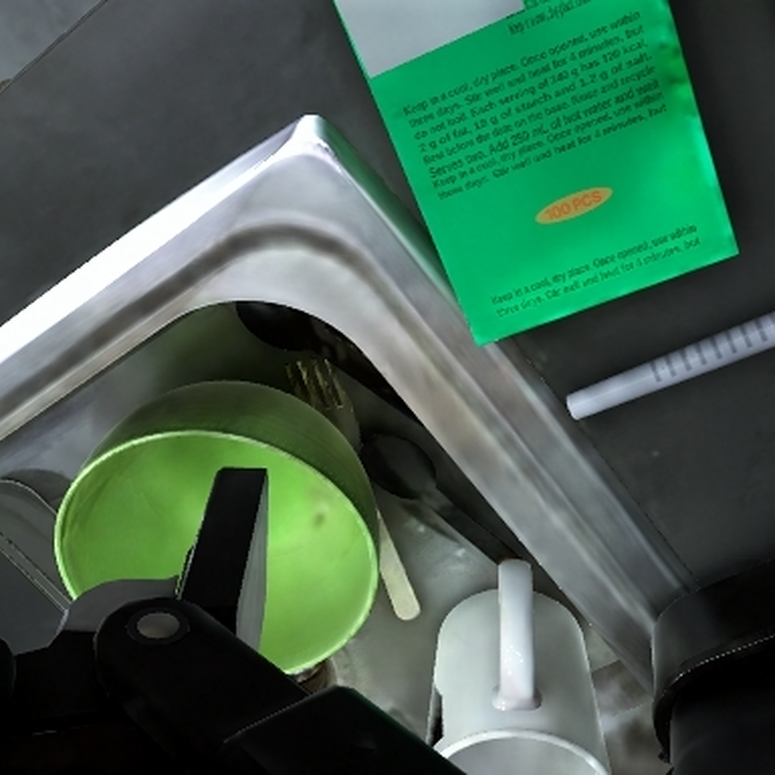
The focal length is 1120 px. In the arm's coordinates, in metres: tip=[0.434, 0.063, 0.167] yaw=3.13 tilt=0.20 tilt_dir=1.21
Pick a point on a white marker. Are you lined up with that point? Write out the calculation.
White marker: at (769, 327)
Spot straight below the gripper: (520, 129)
Error right in the picture: about 0.086 m
Error up in the picture: about -0.062 m
Picture right, in the arm's axes = (cos(yaw), sin(yaw)) = (cos(3.13), sin(3.13)) = (-1.000, 0.012)
Picture up, in the arm's axes = (-sin(yaw), cos(yaw)) = (-0.012, -1.000)
Move = error right * picture right + error up * picture up = 0.086 * (-1.000, 0.012) + (-0.062) * (-0.012, -1.000) = (-0.085, 0.063) m
Goal = tip + move = (0.434, 0.063) + (-0.085, 0.063) = (0.349, 0.126) m
Distance to move = sqrt((-0.085)^2 + 0.063^2) = 0.106 m
Lined up (within 0.02 m)? 0.106 >= 0.02, so no
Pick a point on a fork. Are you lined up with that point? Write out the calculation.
Fork: at (340, 420)
Spot straight below the gripper: (520, 129)
Error right in the picture: about -0.058 m
Error up in the picture: about -0.198 m
Picture right, in the arm's axes = (cos(yaw), sin(yaw)) = (cos(3.13), sin(3.13)) = (-1.000, 0.012)
Picture up, in the arm's axes = (-sin(yaw), cos(yaw)) = (-0.012, -1.000)
Move = error right * picture right + error up * picture up = -0.058 * (-1.000, 0.012) + (-0.198) * (-0.012, -1.000) = (0.060, 0.197) m
Goal = tip + move = (0.434, 0.063) + (0.060, 0.197) = (0.494, 0.260) m
Distance to move = sqrt(0.060^2 + 0.197^2) = 0.206 m
Lined up (within 0.02 m)? 0.206 >= 0.02, so no
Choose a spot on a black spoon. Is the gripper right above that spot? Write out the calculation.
Black spoon: at (402, 471)
Spot straight below the gripper: (520, 129)
Error right in the picture: about -0.025 m
Error up in the picture: about -0.223 m
Picture right, in the arm's axes = (cos(yaw), sin(yaw)) = (cos(3.13), sin(3.13)) = (-1.000, 0.012)
Picture up, in the arm's axes = (-sin(yaw), cos(yaw)) = (-0.012, -1.000)
Move = error right * picture right + error up * picture up = -0.025 * (-1.000, 0.012) + (-0.223) * (-0.012, -1.000) = (0.028, 0.223) m
Goal = tip + move = (0.434, 0.063) + (0.028, 0.223) = (0.462, 0.286) m
Distance to move = sqrt(0.028^2 + 0.223^2) = 0.225 m
Lined up (within 0.02 m)? 0.225 >= 0.02, so no
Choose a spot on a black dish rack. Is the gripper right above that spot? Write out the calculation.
Black dish rack: at (699, 630)
Spot straight below the gripper: (520, 129)
Error right in the picture: about 0.082 m
Error up in the picture: about -0.167 m
Picture right, in the arm's axes = (cos(yaw), sin(yaw)) = (cos(3.13), sin(3.13)) = (-1.000, 0.012)
Picture up, in the arm's axes = (-sin(yaw), cos(yaw)) = (-0.012, -1.000)
Move = error right * picture right + error up * picture up = 0.082 * (-1.000, 0.012) + (-0.167) * (-0.012, -1.000) = (-0.080, 0.168) m
Goal = tip + move = (0.434, 0.063) + (-0.080, 0.168) = (0.354, 0.231) m
Distance to move = sqrt((-0.080)^2 + 0.168^2) = 0.186 m
Lined up (within 0.02 m)? 0.186 >= 0.02, so no
